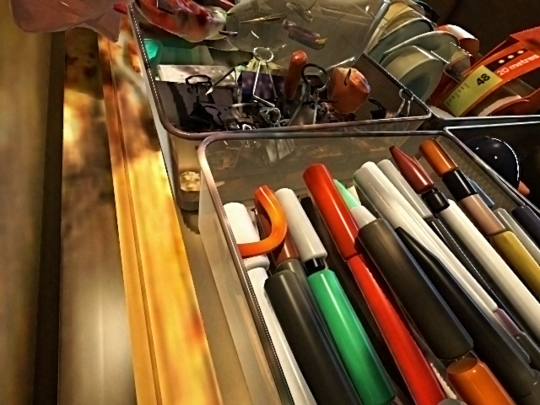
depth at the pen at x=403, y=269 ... 3.0 inches
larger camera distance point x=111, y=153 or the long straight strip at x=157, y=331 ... point x=111, y=153
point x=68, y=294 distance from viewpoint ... 3.3 inches
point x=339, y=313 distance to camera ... 3.0 inches
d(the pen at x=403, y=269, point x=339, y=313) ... 0.9 inches
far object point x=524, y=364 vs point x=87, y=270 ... point x=87, y=270
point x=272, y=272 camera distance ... 4.1 inches
